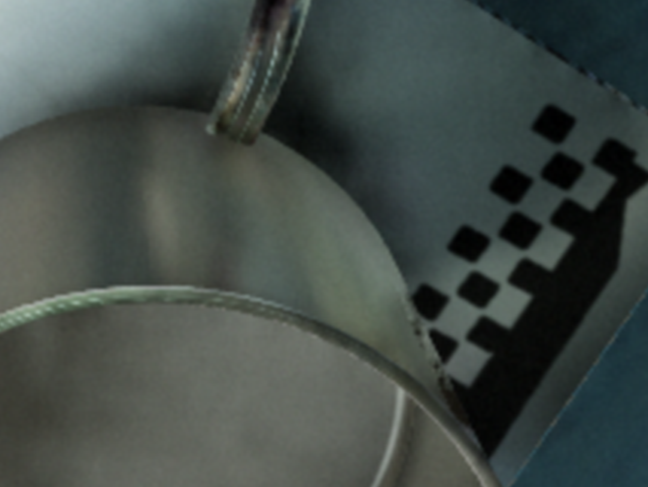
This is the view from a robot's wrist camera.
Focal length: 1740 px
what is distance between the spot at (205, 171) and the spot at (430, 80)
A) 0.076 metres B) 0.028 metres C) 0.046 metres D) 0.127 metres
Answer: C) 0.046 metres
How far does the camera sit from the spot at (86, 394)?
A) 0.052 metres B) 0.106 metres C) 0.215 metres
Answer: C) 0.215 metres
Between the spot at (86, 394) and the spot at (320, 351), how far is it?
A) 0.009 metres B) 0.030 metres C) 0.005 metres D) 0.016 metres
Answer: B) 0.030 metres
